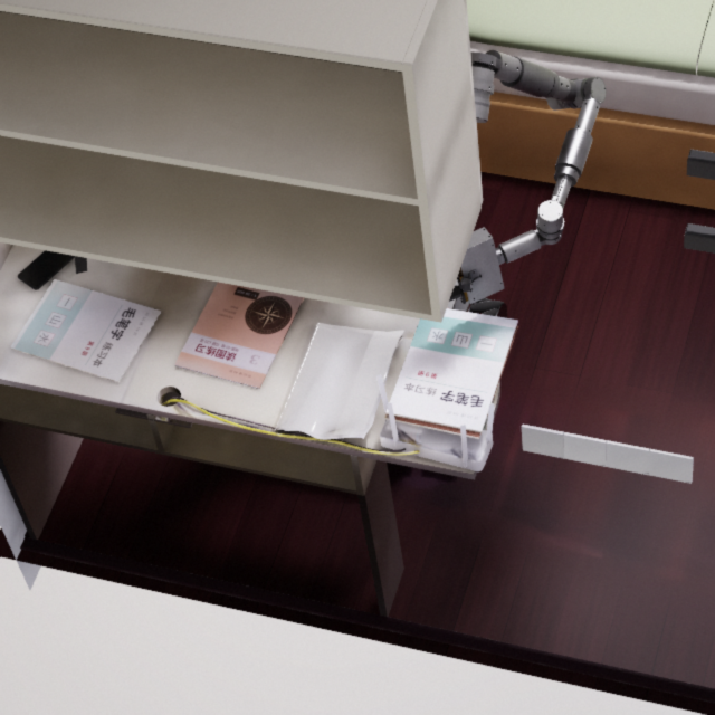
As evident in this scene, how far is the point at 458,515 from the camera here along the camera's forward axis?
17.282ft

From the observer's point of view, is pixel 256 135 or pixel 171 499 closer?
pixel 256 135

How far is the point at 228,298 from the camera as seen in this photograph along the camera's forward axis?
15.718 ft

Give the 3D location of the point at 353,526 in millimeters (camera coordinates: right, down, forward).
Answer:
(-10, 426, 5280)

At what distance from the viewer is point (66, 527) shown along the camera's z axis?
5.366 meters

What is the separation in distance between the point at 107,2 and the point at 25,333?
4.454ft

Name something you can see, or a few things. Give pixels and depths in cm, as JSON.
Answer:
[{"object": "black phone", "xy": [43, 263], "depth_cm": 491.0}, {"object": "white plastic cover", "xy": [339, 391], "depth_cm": 459.2}, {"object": "white wall socket panel", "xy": [604, 458], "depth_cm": 423.3}]

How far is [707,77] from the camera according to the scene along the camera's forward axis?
541.1 centimetres

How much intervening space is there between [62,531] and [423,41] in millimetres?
2282

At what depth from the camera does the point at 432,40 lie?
11.621 feet

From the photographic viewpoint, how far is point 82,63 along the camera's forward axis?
4.006 m

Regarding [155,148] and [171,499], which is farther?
[171,499]

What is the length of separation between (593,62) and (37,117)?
200.1cm

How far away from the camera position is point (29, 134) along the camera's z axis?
3.909 meters

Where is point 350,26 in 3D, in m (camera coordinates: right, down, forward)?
(-0.012, -0.554, 3.508)

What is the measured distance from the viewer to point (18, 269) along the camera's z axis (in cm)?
491.7

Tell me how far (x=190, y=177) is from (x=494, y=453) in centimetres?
143.9

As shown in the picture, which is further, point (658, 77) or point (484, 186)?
point (484, 186)
